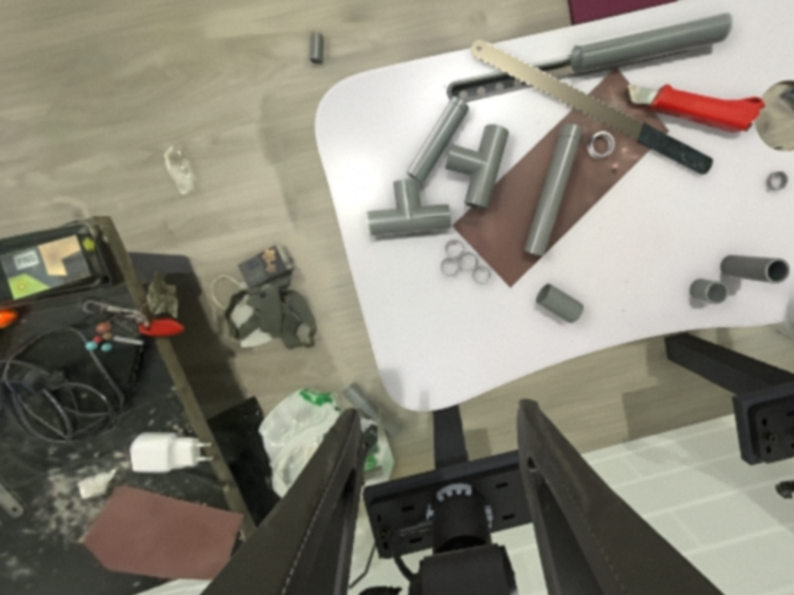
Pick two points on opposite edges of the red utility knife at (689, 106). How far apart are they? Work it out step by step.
Physical span ≈ 13.6 cm
Opposite edges: (629, 98), (756, 116)
Apparent span = sqrt((756 - 629)^2 + (116 - 98)^2) = 128 px
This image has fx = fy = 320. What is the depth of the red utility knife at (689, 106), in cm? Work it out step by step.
Depth = focal length * physical span / apparent span = 320 * 13.6 / 128 = 34.0 cm
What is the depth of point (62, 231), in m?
0.34
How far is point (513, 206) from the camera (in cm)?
35.4
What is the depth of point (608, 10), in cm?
56.1
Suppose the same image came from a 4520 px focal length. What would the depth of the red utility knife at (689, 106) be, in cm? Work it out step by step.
Depth = focal length * physical span / apparent span = 4520 * 13.6 / 128 = 480.2 cm
